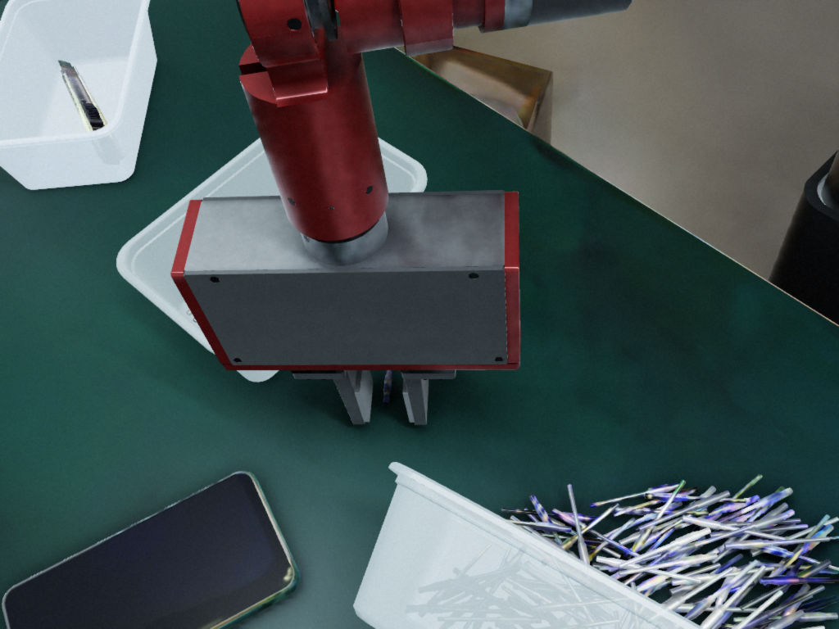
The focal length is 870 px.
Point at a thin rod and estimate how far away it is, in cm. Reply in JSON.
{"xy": [699, 506], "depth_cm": 45.1}
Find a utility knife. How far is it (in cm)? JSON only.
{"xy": [86, 101], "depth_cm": 67.9}
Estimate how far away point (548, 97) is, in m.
0.949
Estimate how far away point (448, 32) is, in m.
0.261
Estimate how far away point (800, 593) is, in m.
0.426
